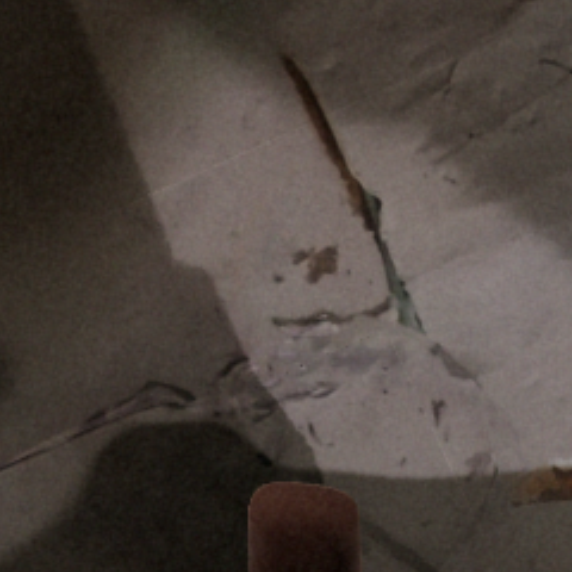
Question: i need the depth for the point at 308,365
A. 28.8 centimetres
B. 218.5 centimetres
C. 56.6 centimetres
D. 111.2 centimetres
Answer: A

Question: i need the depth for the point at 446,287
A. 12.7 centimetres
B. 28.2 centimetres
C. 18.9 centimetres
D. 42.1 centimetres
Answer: B

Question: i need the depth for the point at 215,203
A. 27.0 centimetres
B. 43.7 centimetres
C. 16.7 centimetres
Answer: A

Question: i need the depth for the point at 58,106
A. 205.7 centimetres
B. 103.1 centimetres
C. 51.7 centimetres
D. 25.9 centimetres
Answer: D

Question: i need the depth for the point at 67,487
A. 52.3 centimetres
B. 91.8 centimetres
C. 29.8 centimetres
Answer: C

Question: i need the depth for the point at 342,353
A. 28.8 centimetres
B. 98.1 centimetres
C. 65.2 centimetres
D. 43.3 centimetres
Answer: A

